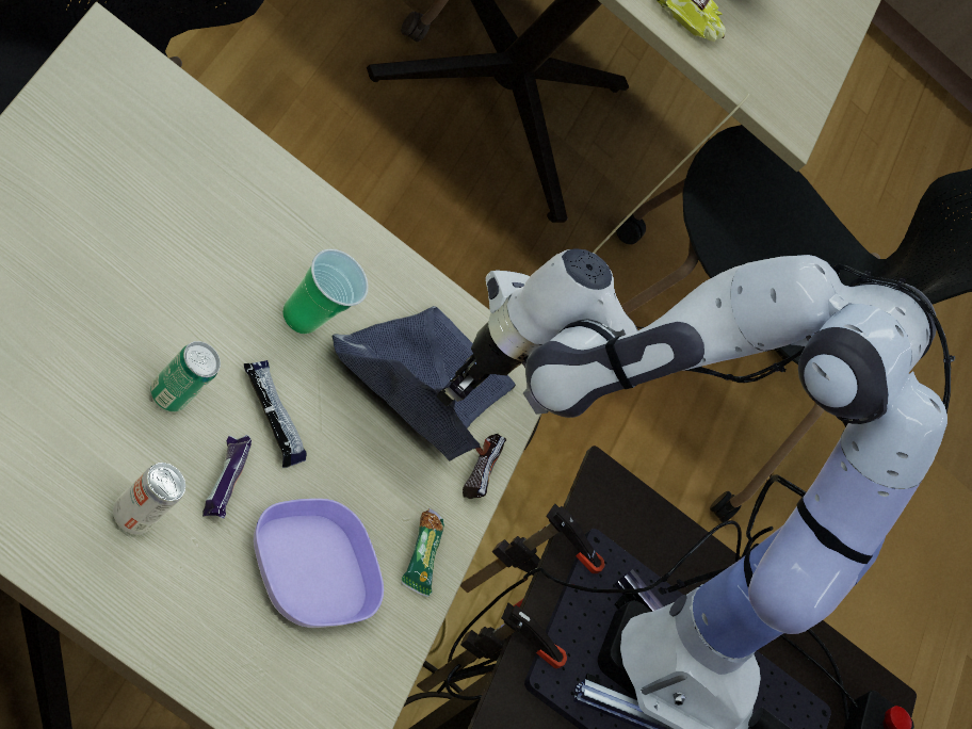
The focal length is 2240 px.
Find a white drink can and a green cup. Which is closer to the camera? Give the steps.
White drink can: at (135, 515), depth ≈ 285.9 cm
Green cup: at (312, 304), depth ≈ 316.3 cm
Depths: 285.9 < 316.3
Closer: white drink can
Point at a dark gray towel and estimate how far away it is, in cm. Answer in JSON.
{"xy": [430, 357], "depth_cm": 333.8}
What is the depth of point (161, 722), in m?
3.615
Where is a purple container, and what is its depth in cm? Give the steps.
Location: (337, 559)
Edges: (302, 498), (334, 626)
Apparent size = √((334 − 302)² + (626 − 498)²) = 132 px
True size ≈ 18.2 cm
Depth = focal length × true size / apparent size = 2240 × 18.2 / 132 = 308.8 cm
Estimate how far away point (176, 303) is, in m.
3.133
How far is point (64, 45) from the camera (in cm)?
326.1
